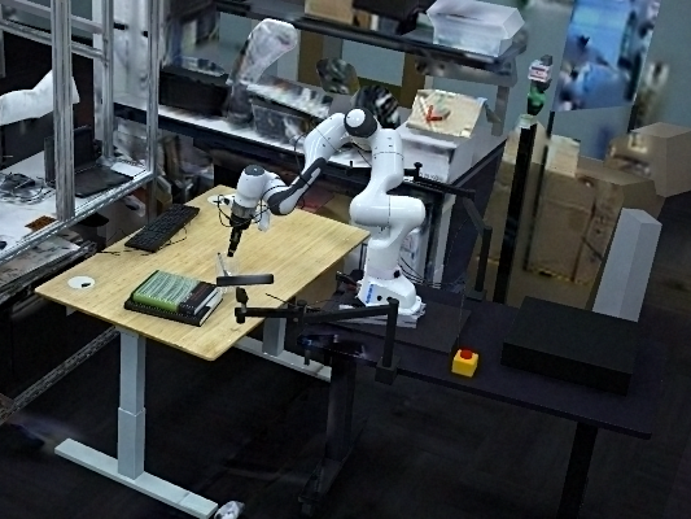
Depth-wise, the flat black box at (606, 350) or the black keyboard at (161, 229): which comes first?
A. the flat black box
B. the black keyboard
A
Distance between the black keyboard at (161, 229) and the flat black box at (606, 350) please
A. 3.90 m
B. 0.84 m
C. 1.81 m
C
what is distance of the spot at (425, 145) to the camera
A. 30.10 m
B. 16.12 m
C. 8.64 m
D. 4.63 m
D
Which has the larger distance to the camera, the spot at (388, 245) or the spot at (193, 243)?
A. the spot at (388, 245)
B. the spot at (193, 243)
B
